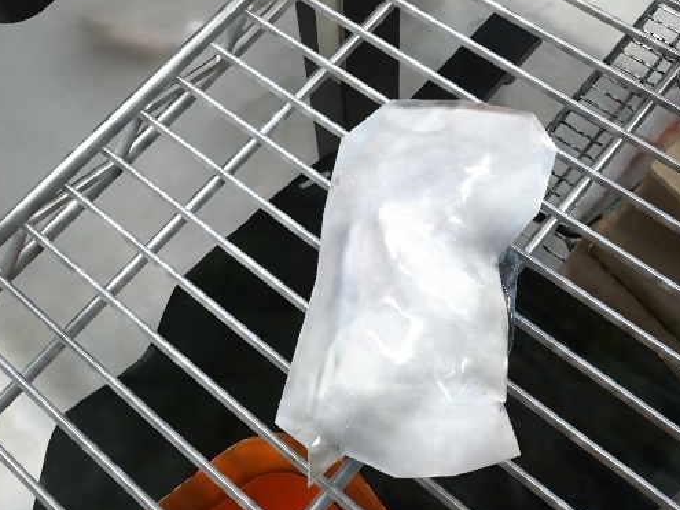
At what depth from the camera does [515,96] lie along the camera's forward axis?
1138 mm

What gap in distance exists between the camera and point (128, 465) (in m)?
0.61

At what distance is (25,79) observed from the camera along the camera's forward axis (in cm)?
119.6

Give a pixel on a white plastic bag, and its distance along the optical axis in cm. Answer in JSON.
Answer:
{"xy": [382, 326], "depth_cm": 23.2}

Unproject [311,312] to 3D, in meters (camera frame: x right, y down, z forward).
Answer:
(-0.009, 0.017, 0.262)

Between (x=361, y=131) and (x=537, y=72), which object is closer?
(x=361, y=131)

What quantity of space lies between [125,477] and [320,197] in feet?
1.29

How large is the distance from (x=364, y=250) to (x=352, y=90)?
557 millimetres

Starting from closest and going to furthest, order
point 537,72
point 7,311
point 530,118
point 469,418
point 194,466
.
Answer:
point 469,418 < point 530,118 < point 194,466 < point 7,311 < point 537,72

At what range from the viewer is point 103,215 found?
12.24 inches

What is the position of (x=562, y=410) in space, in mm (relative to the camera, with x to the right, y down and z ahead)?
(147, 102, 587)

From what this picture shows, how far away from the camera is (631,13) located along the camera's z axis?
3.872 feet

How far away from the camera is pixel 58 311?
3.451ft

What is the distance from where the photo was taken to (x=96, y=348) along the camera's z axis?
103.0cm

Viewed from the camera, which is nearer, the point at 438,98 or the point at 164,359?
the point at 164,359

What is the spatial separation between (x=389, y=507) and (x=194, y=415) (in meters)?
0.15

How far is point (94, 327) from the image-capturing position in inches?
40.98

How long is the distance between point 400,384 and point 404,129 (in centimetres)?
9.6
